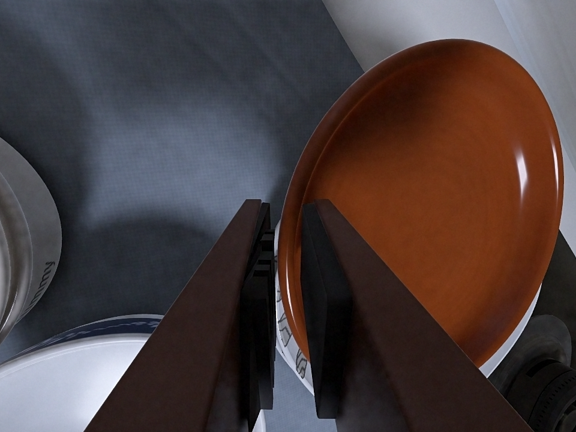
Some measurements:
Compare the point at (321,185) with the point at (231,111): which one is closer to the camera? -> The point at (321,185)
Report the depth value at the point at (533,398). -> 0.251 m
How far is the point at (218,306) away from the point at (159,306)? -> 0.133 m
In this picture, how far from the camera is the point at (214,168)? -> 0.130 m
Depth of the point at (417,224) from the viewer? -> 0.100 m
Which is the far one, the point at (218,306) or the point at (159,306)? -> The point at (159,306)
